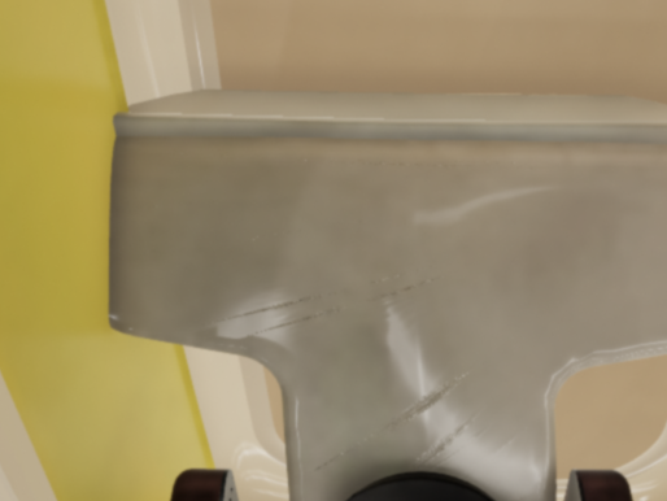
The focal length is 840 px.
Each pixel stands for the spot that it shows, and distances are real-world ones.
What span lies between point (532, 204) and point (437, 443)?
3.2 cm

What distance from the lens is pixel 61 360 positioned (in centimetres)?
9.8

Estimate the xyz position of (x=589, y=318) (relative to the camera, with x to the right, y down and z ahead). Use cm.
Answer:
(3.2, 0.9, 10.5)

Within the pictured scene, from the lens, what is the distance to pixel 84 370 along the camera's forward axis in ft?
0.343

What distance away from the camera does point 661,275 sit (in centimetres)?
10.4

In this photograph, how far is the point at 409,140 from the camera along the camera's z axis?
0.105 meters

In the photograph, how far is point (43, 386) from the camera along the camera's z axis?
94 mm

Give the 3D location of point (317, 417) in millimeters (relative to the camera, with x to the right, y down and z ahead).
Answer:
(-2, 21, 110)

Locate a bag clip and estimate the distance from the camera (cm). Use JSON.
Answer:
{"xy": [404, 436], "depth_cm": 10.8}

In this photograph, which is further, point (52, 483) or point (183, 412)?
point (183, 412)

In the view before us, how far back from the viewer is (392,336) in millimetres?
106

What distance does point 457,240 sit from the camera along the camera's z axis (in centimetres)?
10.3

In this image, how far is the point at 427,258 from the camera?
10.4 centimetres

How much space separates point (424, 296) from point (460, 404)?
0.015 metres

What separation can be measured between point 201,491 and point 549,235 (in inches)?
2.11

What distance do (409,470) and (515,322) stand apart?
0.023 meters
